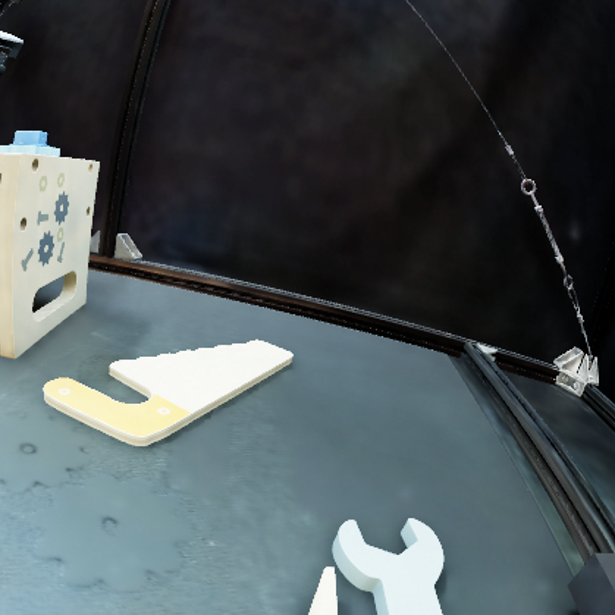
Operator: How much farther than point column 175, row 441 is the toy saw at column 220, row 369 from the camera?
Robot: 74 millimeters
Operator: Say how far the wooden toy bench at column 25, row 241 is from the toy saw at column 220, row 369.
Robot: 151 millimeters
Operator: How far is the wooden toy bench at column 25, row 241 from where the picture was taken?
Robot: 201 millimeters
